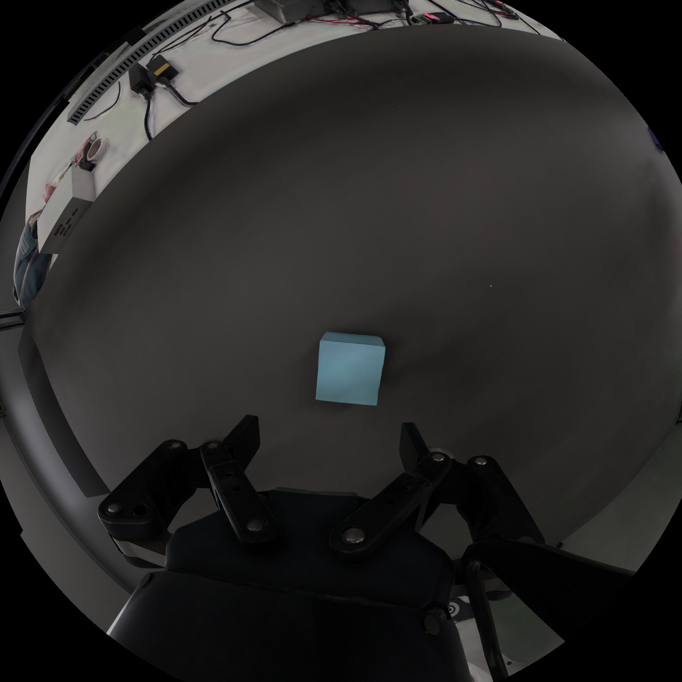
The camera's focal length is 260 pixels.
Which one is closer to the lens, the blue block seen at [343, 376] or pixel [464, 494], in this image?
Pixel [464, 494] is closer.
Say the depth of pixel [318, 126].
0.245 metres or so.
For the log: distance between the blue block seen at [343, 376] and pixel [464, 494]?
Close to 0.163 metres.
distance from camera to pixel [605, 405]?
Estimated at 0.287 metres.
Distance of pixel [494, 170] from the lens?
Close to 0.242 metres.
